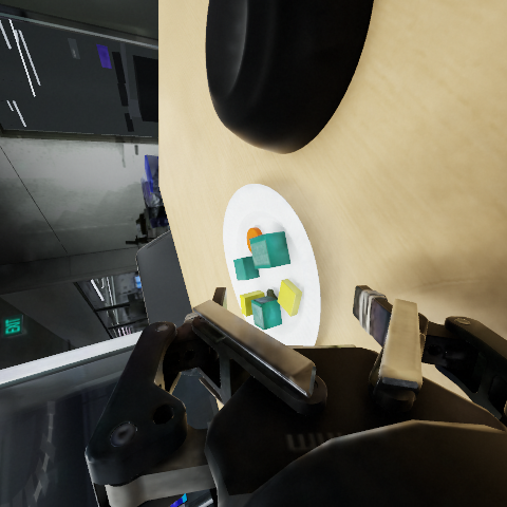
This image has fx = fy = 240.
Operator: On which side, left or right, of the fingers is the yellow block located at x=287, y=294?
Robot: right
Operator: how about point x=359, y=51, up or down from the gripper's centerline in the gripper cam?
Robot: up
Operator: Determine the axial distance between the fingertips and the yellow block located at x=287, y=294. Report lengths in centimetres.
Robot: 8.3
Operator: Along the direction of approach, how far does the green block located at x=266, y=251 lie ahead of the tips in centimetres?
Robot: 8.9
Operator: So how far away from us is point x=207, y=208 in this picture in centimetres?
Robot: 51.2
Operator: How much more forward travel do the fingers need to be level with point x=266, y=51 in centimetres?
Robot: 2.8
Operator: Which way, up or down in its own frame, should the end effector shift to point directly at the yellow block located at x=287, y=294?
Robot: down
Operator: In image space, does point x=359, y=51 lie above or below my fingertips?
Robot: Above.
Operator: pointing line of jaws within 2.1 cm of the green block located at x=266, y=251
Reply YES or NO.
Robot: YES.
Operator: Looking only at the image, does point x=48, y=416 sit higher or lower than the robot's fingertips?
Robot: Lower.
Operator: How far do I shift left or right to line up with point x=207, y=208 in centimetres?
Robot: 11.0 to the left
